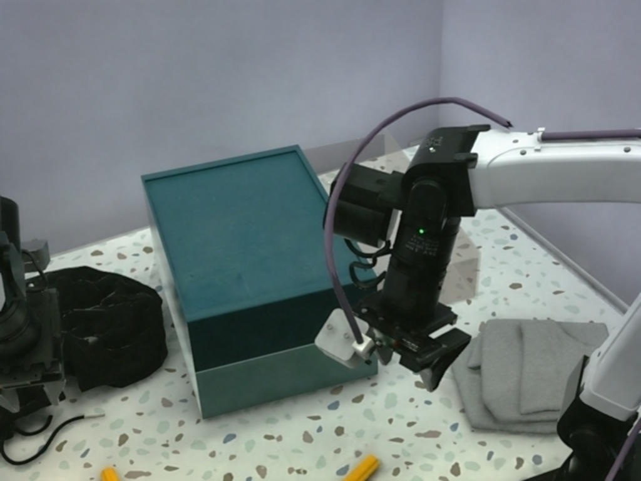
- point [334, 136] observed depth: 1.6 m
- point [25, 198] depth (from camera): 1.4 m
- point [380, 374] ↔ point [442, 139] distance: 0.4 m
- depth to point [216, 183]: 1.3 m
